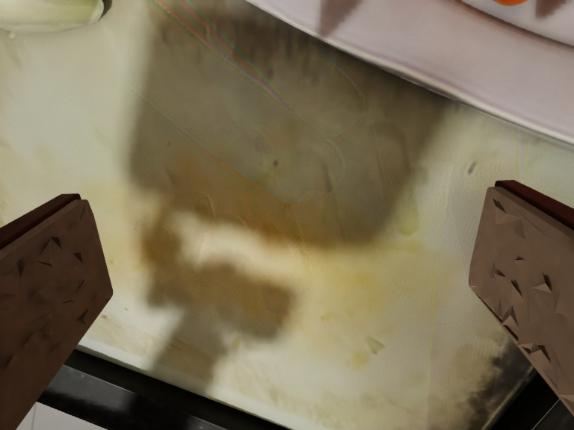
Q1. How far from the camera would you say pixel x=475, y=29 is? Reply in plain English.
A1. I'd estimate 0.148 m.

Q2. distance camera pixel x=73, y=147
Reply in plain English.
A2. About 0.197 m.

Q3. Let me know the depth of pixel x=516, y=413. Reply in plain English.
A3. I'd estimate 0.219 m.

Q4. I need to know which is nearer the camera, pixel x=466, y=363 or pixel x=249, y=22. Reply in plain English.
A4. Should be pixel x=249, y=22.

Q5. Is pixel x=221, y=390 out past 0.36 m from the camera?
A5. nope

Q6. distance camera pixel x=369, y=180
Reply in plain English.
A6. The camera is 0.182 m from pixel x=369, y=180.

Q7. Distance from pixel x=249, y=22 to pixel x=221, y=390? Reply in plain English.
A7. I get 0.223 m.

